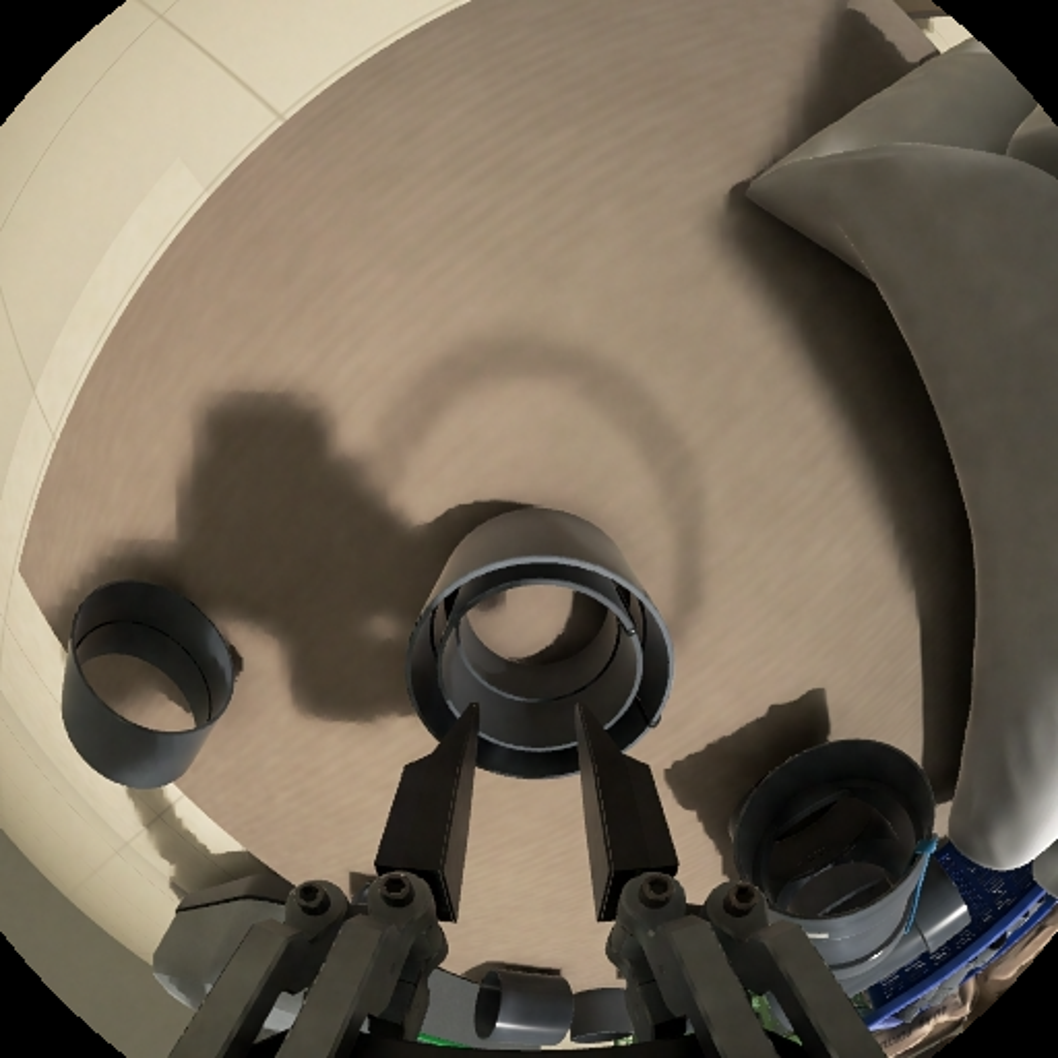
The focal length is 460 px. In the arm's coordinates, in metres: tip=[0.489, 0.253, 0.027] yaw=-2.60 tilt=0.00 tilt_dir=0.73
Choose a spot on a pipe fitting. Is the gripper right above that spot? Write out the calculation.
Pipe fitting: pixel (881, 784)
Going straight down, the gripper lands at: (528, 588)
Gap right in the picture ≈ 0.202 m
Gap up in the picture ≈ -0.109 m
Picture right, in the arm's axes = (cos(yaw), sin(yaw)) = (cos(-2.60), sin(-2.60)) = (-0.857, -0.516)
Picture up, in the arm's axes = (-sin(yaw), cos(yaw)) = (0.516, -0.857)
Move = gap right * picture right + gap up * picture up = 0.202 * (-0.857, -0.516) + (-0.109) * (0.516, -0.857) = (-0.229, -0.011) m
Goal = tip + move = (0.489, 0.253) + (-0.229, -0.011) = (0.260, 0.242) m
Length of the move = sqrt((-0.229)^2 + (-0.011)^2) = 0.229 m
Lined up (within 0.02 m)? 0.229 >= 0.02, so no
